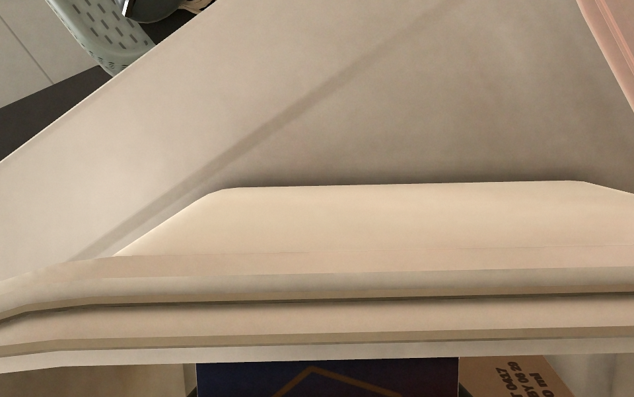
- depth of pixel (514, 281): 6.0 cm
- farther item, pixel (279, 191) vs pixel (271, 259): Pixel (279, 191)
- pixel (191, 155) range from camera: 17.2 cm
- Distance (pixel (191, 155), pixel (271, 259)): 11.5 cm
